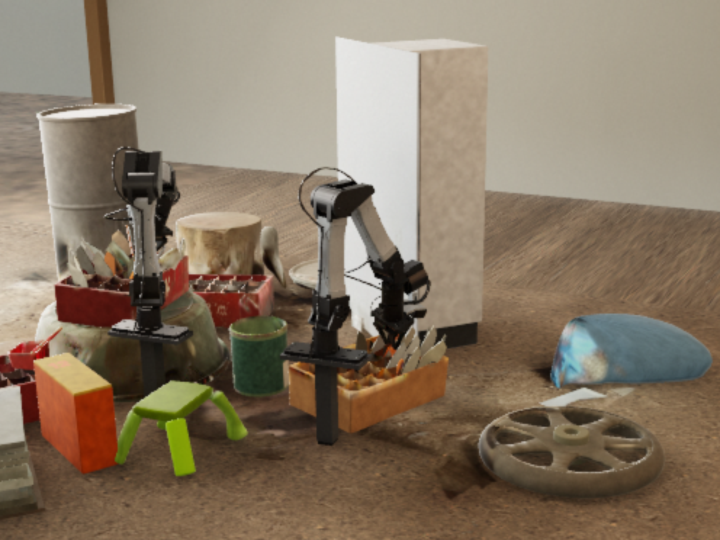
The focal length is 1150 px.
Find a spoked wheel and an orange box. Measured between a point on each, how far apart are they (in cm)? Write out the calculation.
Spoked wheel: pixel (568, 439), depth ≈ 270.2 cm
Orange box: pixel (82, 443), depth ≈ 271.4 cm
Offset across the image ≈ 114.1 cm
Depth offset = 271.4 − 270.2 = 1.2 cm
Total distance = √(offset across the image² + depth offset²) = √(114.1² + 1.2²) = 114.1 cm
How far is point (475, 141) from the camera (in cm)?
331.4
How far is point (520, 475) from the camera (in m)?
2.60
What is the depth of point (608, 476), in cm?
255.7
